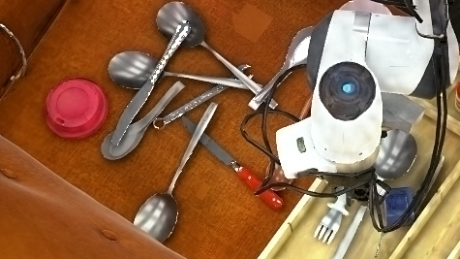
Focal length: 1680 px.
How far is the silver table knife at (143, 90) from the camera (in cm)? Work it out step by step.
True size ≈ 21.9 cm
Opposite edges: (112, 141), (188, 21)
Size in pixels = √((188 − 112)² + (141 − 21)²) = 142 px
Distance from the camera = focal length × true size / size in pixels = 1680 × 21.9 / 142 = 259.1 cm
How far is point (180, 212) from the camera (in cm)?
247.5
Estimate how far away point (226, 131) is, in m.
2.507
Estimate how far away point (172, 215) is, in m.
2.465
